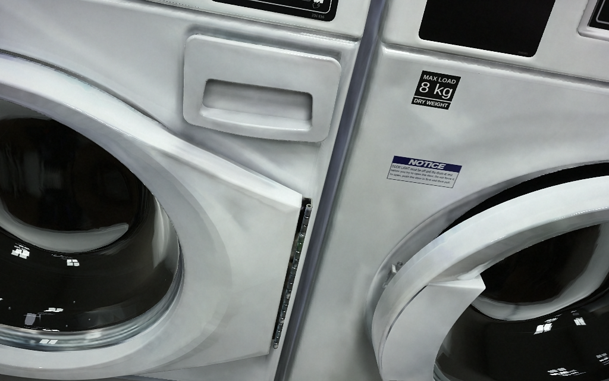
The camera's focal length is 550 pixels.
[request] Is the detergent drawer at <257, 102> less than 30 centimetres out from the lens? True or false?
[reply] False
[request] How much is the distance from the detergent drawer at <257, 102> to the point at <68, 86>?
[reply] About 17.3 centimetres
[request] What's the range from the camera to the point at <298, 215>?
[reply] About 57.3 centimetres
